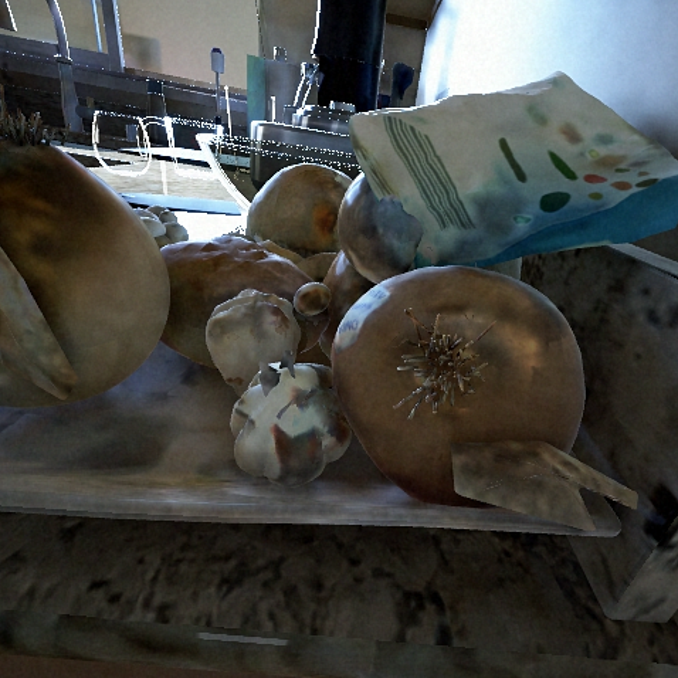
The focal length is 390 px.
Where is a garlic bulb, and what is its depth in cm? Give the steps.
Position in the image: (271, 322)
Edge pixels: (212, 361), (328, 288)
Size in the image = √((328 - 212)² + (361 - 288)²) = 137 px
True size ≈ 5.8 cm
Depth = focal length · true size / size in the image = 390 · 5.8 / 137 = 16.5 cm
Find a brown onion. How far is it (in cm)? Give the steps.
Position in the image: (431, 351)
Edge pixels: (416, 269), (512, 510)
Size in the image = √((512 - 416)² + (510 - 269)²) = 259 px
True size ≈ 7.7 cm
Depth = focal length · true size / size in the image = 390 · 7.7 / 259 = 11.6 cm
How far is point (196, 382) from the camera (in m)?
0.20
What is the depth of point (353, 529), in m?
0.14
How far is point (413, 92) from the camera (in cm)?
137.9
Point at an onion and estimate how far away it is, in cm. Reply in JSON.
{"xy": [31, 328], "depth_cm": 11.4}
